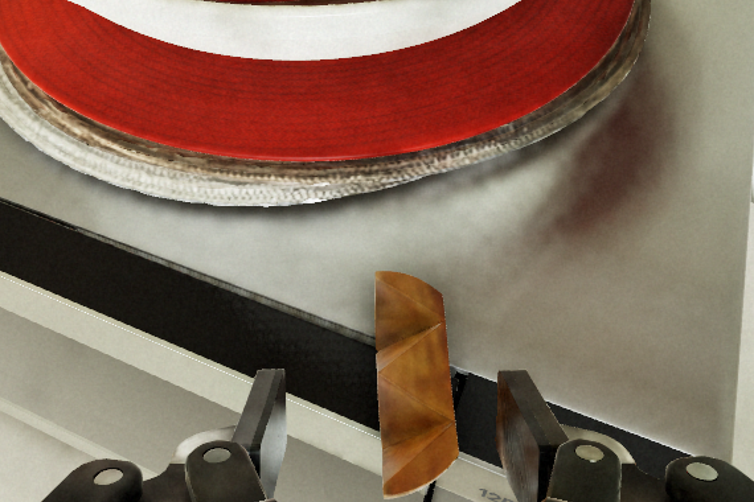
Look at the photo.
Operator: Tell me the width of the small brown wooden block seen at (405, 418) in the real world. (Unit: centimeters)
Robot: 2.4 centimeters
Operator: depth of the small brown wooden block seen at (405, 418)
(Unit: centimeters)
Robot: 21.8 centimeters
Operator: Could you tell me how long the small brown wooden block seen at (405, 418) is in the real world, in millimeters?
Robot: 70 millimeters
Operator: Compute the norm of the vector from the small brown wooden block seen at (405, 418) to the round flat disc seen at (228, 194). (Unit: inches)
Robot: 4.8 inches
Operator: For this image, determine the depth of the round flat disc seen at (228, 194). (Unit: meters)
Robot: 0.289 meters
